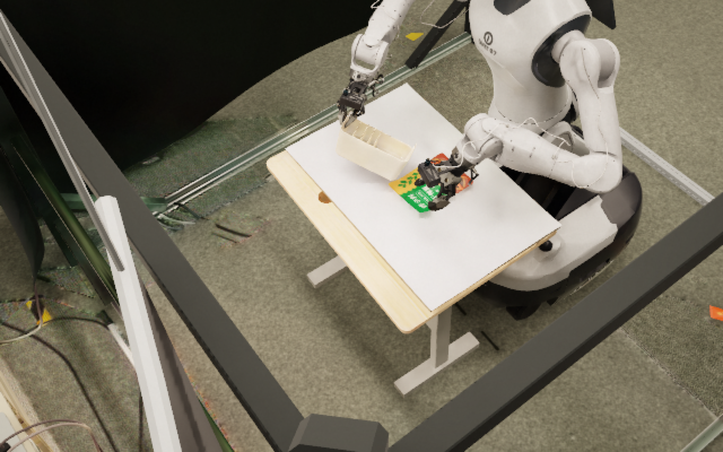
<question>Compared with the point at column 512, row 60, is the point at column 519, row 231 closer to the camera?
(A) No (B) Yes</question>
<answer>A</answer>
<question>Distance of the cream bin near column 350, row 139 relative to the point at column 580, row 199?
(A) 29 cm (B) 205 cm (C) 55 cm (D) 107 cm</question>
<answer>D</answer>
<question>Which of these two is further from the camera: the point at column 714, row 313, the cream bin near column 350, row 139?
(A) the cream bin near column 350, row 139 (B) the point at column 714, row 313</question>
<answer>B</answer>
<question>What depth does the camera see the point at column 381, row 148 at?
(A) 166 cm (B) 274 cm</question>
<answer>B</answer>
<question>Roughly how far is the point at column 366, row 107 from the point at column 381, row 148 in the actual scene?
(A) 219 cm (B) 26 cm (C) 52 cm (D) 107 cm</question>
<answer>B</answer>
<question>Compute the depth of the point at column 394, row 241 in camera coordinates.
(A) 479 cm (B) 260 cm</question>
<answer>B</answer>
